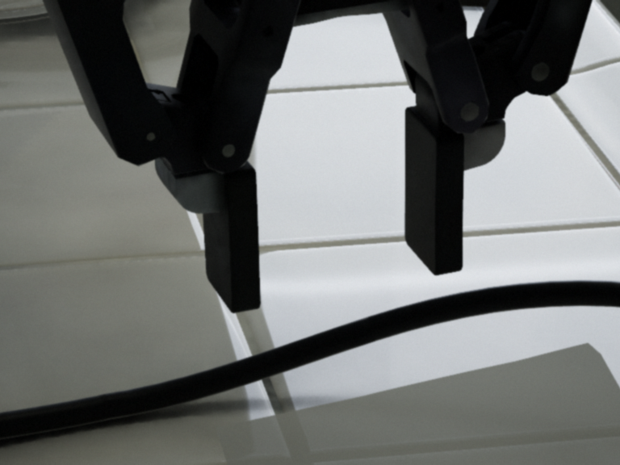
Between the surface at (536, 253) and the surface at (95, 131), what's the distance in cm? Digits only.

19.6

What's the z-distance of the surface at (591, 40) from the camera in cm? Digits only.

113.5

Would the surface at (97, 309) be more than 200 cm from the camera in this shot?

No

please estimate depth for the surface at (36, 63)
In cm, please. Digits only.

112.0

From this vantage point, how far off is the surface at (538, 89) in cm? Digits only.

64.8

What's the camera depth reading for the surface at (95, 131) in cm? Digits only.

105.0

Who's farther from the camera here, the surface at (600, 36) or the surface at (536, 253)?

surface at (600, 36)

